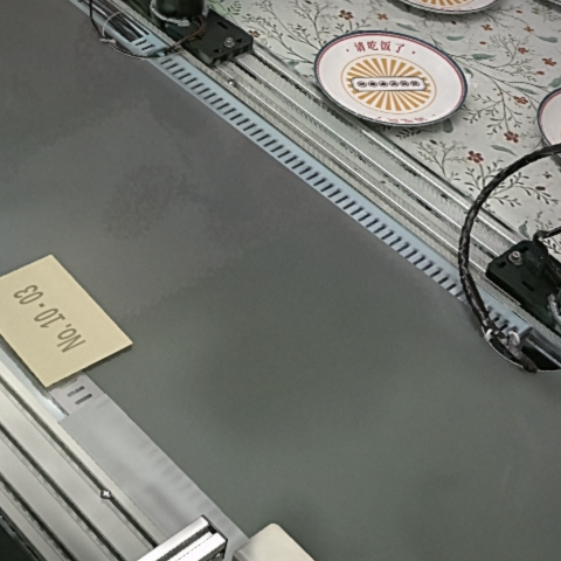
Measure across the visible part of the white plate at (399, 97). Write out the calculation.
True size ~ 18.0 cm
Opposite edges: (314, 59), (466, 97)
Apparent size = sqrt((466 - 314)**2 + (97 - 59)**2) = 157 px
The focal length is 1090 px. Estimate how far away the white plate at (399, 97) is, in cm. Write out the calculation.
Depth = focal length * true size / apparent size = 1090 * 18.0 / 157 = 125.0 cm
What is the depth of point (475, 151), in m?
1.220
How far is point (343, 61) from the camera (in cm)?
128.6
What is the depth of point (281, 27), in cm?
133.1
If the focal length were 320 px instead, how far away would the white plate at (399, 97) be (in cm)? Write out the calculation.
Depth = focal length * true size / apparent size = 320 * 18.0 / 157 = 36.7 cm
